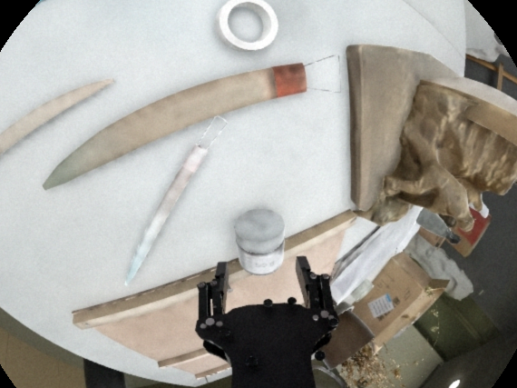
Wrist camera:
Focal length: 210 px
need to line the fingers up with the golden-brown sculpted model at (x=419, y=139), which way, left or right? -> Right!
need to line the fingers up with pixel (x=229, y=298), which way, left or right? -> Left!
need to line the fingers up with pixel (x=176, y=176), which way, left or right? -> Left!
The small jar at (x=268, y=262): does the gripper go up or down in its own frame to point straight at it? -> Go down.
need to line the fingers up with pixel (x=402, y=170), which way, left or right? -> Right!
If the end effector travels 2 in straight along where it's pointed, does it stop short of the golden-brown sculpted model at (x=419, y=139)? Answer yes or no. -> Yes
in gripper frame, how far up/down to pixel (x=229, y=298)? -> Move the gripper 13.1 cm down.
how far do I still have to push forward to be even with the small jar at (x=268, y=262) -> 1.7 cm along the approach axis.
